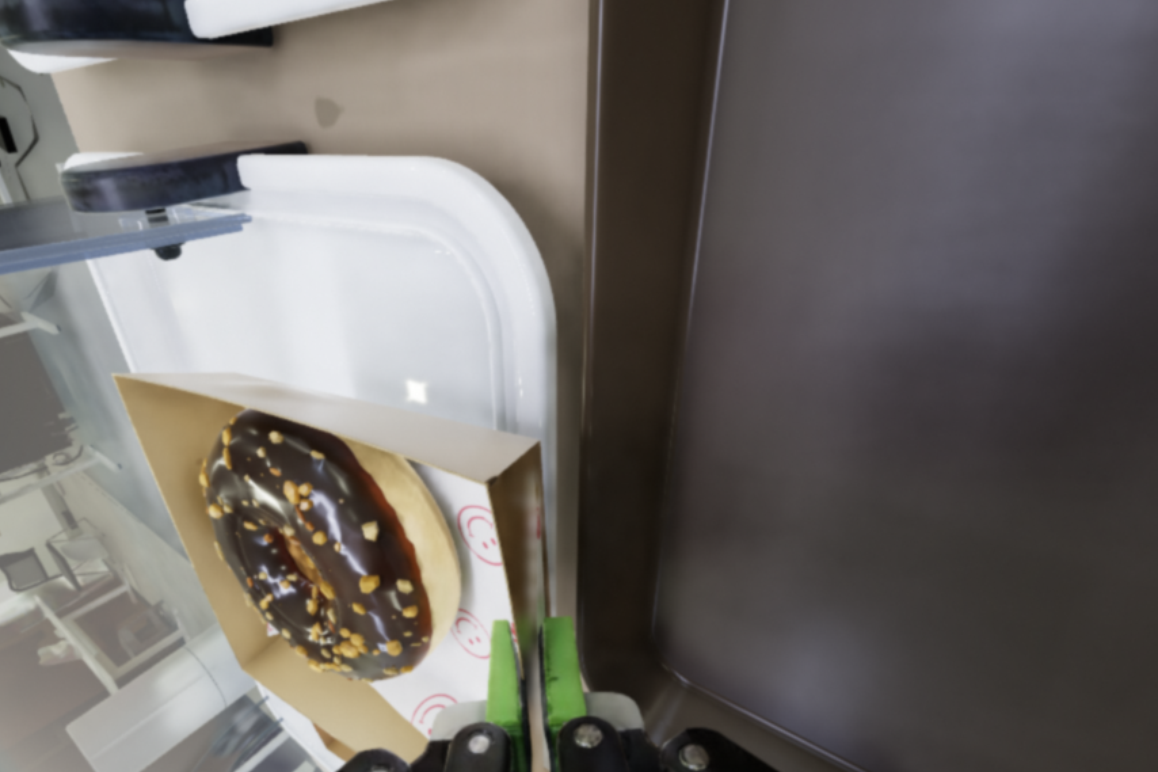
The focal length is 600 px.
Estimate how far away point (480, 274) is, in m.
0.164
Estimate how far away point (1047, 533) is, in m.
0.128
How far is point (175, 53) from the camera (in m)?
0.215
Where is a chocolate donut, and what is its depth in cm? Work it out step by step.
Location: (372, 575)
Endpoints: (222, 429), (438, 645)
Span in the image = sqrt((438 - 222)**2 + (645 - 429)**2) = 305 px
Physical span ~ 8.5 cm
Distance from the camera = focal length * physical span / span in the image = 600 * 8.5 / 305 = 16.7 cm
